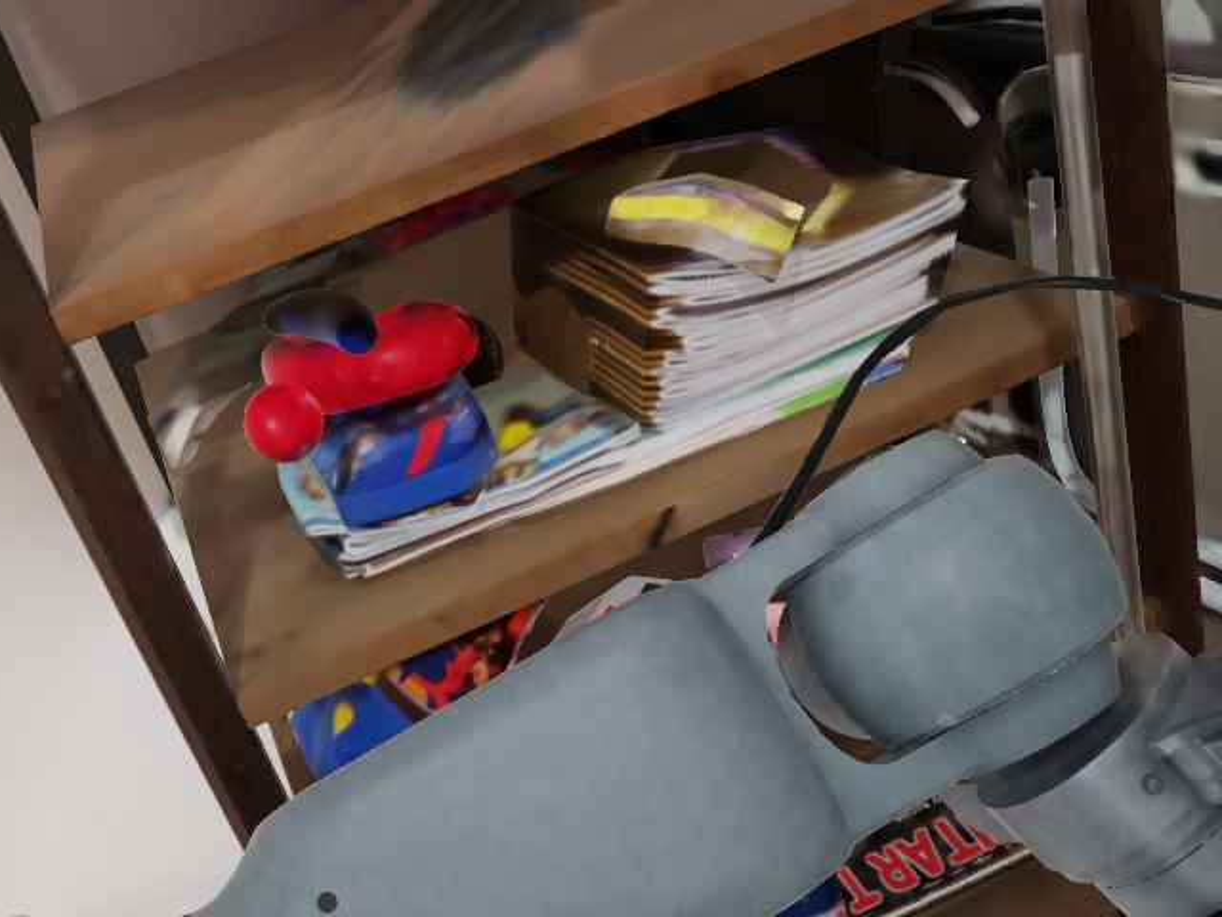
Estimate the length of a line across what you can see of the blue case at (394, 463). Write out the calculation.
Actual span ≈ 8.9 cm
Opposite edges: (319, 487), (492, 433)
Apparent span = √((492 − 319)² + (487 − 433)²) = 181 px
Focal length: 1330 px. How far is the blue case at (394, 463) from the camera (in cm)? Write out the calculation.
Depth = focal length × actual span / apparent span = 1330 × 8.9 / 181 = 65.4 cm
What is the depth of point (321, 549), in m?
0.650
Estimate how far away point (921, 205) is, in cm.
65.4
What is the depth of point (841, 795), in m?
0.381
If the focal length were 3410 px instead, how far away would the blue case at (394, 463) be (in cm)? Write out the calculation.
Depth = focal length × actual span / apparent span = 3410 × 8.9 / 181 = 167.7 cm
